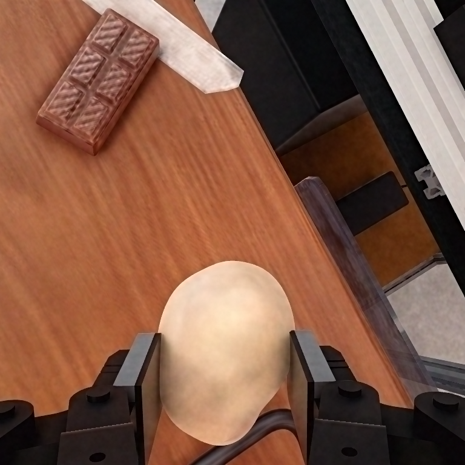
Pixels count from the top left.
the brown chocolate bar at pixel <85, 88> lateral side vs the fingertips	Left.
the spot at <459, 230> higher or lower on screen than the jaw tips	Higher.
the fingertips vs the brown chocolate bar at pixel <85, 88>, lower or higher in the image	Lower.
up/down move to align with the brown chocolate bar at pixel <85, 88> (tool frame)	9.0 cm up.
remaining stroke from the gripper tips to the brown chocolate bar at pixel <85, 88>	10.5 cm.
